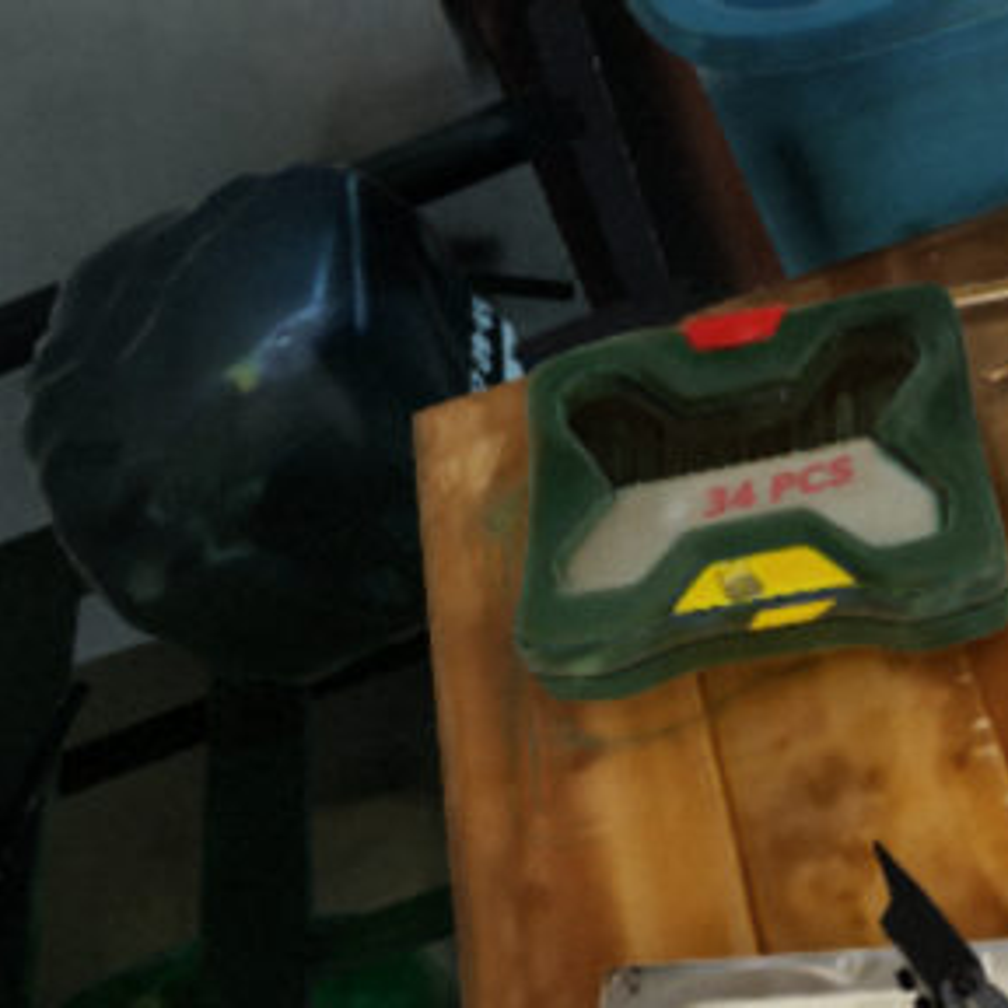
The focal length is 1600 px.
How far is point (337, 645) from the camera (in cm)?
115.2
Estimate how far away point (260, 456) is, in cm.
100.3
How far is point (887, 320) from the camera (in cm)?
61.5
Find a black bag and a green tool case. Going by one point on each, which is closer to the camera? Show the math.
Black bag: pixel (285, 491), depth ≈ 102.7 cm
Green tool case: pixel (782, 502), depth ≈ 57.9 cm
Compare the depths: 57.9 < 102.7
Answer: green tool case
